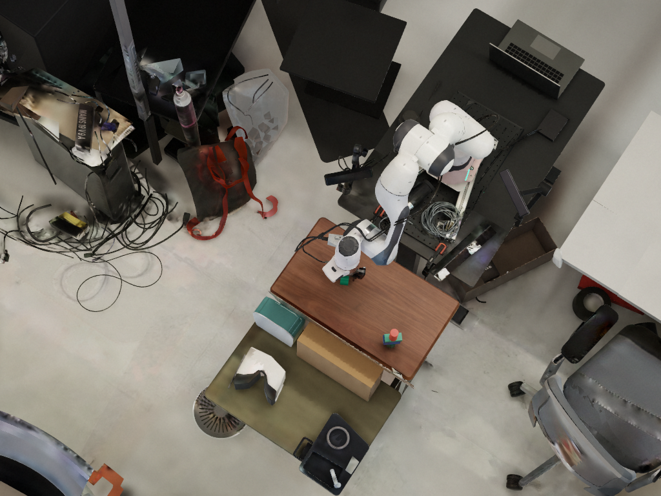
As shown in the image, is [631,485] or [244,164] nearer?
[631,485]

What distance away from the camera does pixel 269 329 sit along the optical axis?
462.2 centimetres

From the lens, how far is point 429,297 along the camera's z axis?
4.593 meters

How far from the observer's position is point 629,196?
4.658m

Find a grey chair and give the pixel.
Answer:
(618,380)

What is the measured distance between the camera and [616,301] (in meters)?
5.360

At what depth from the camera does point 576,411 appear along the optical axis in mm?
4677

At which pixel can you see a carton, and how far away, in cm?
(361, 375), 441.0 cm

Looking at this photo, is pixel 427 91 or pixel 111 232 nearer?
pixel 427 91

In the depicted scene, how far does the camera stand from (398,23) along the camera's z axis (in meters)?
5.074

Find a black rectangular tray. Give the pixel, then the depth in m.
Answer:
(336, 465), 4.492 m

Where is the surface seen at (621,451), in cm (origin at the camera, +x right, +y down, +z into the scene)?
(106.4, 74.1, 463.4)

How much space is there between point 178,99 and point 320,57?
588mm

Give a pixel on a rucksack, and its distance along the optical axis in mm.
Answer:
(225,170), 5332 mm

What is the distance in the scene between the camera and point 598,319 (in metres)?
4.505

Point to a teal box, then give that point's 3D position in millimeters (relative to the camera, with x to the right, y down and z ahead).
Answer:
[278,326], at (-184, 278, 4497)

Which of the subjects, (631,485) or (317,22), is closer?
(631,485)

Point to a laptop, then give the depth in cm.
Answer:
(541,50), 496.1 cm

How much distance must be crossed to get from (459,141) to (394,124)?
2.222 ft

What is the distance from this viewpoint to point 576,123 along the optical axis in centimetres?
487.7

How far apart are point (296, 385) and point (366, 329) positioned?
0.335m

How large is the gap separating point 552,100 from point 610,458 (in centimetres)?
149.4

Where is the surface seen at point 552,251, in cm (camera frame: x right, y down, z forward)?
(92.5, 1.5, 529.8)
